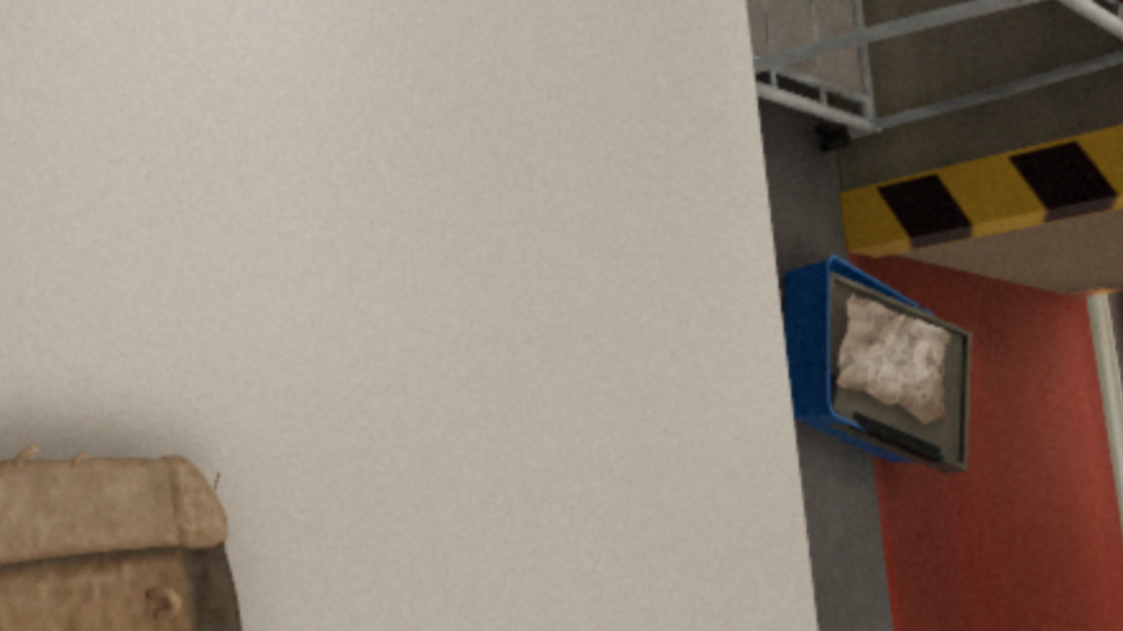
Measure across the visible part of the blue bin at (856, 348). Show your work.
Real size: about 23.0 cm
Edges: (873, 454), (878, 281)
Size in pixels = sqrt((878 - 873)^2 + (454 - 281)^2) = 173 px
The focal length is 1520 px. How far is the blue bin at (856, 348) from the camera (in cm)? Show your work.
Distance = focal length * real size / size in pixels = 1520 * 23.0 / 173 = 202.1 cm
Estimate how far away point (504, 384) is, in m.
0.37
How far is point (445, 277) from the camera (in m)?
0.37
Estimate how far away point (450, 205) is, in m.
0.37
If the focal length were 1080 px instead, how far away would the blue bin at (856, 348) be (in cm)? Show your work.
Distance = focal length * real size / size in pixels = 1080 * 23.0 / 173 = 143.6 cm
